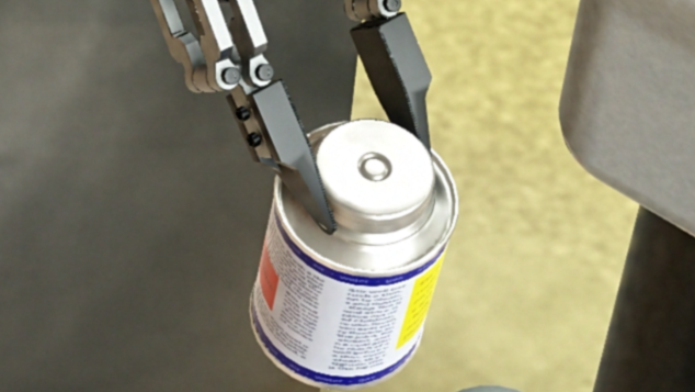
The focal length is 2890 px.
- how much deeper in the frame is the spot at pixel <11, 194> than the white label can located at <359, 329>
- It's 1.10 m farther away.
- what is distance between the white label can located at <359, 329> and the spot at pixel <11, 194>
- Somewhere around 1.13 m.
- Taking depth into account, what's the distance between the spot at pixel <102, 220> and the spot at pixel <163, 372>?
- It's about 0.21 m.
